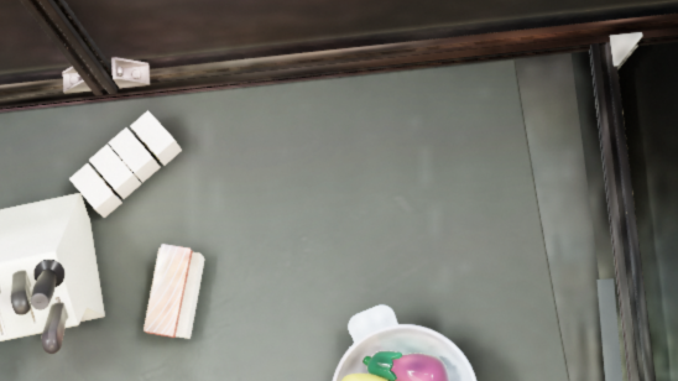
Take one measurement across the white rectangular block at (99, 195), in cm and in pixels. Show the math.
Physical size: about 4.7 cm
Opposite edges: (78, 170), (112, 210)
Apparent size = sqrt((112 - 78)^2 + (210 - 170)^2) = 52 px
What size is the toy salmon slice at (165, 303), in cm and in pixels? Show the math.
Physical size: about 7.6 cm
Opposite edges: (159, 335), (177, 246)
Apparent size = sqrt((177 - 159)^2 + (335 - 246)^2) = 91 px
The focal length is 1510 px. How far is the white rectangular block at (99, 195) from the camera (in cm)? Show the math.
Distance = focal length * physical size / apparent size = 1510 * 4.7 / 52 = 136.5 cm
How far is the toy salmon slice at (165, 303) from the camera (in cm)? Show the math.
Distance = focal length * physical size / apparent size = 1510 * 7.6 / 91 = 126.1 cm
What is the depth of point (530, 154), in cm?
129.6
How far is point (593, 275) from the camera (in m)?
1.26
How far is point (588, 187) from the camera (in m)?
1.28
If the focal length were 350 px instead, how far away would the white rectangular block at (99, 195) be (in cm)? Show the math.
Distance = focal length * physical size / apparent size = 350 * 4.7 / 52 = 31.6 cm
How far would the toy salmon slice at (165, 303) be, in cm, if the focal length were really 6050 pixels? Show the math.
Distance = focal length * physical size / apparent size = 6050 * 7.6 / 91 = 505.3 cm
